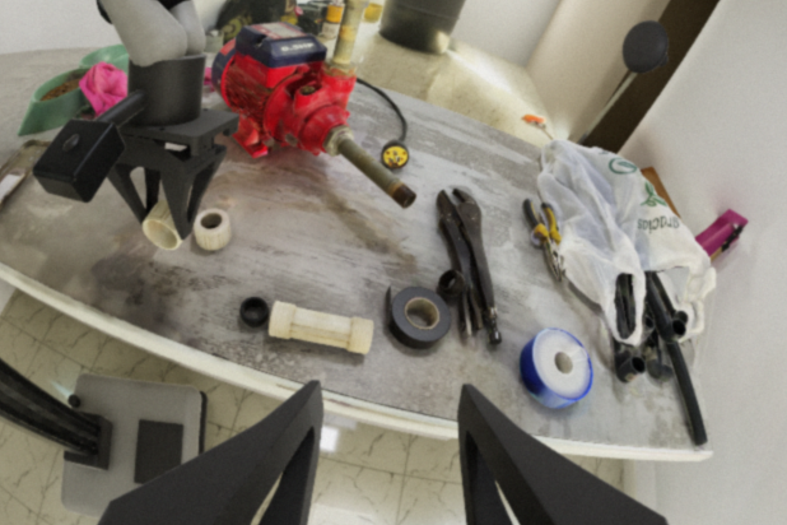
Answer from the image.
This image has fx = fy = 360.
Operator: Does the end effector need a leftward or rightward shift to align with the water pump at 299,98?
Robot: left
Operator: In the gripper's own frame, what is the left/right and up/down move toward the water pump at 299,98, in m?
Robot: left by 0.106 m / up by 0.111 m
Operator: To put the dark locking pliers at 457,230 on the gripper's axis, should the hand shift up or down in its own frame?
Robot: down
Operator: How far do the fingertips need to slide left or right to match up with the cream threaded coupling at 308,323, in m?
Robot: left by 0.071 m
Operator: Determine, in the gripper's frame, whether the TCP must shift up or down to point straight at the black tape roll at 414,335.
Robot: down
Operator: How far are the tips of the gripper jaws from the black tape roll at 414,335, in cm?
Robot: approx. 21.7 cm
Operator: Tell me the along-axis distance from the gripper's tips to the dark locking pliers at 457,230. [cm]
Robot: approx. 33.5 cm
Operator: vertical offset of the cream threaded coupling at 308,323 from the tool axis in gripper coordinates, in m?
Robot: down by 0.076 m
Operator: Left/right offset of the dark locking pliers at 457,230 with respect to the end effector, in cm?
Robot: right by 7.5 cm
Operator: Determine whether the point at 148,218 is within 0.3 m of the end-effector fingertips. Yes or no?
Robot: yes
